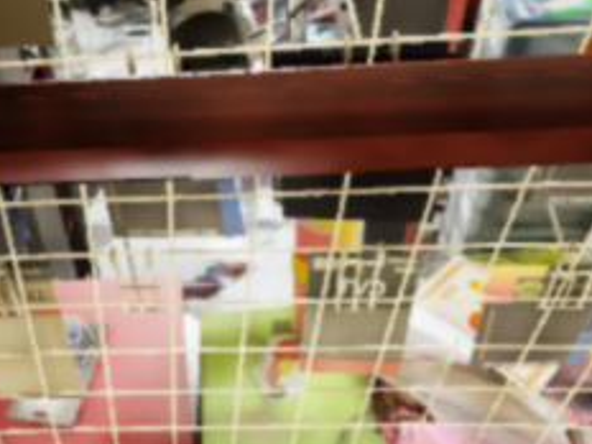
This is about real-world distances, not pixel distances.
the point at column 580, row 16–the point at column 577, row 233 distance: 55.5 cm
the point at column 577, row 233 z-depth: 182.3 cm
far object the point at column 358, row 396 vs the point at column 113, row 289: The point at column 113, row 289
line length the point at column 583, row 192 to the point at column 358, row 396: 33.2 cm
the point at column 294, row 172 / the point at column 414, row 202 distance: 10.4 cm
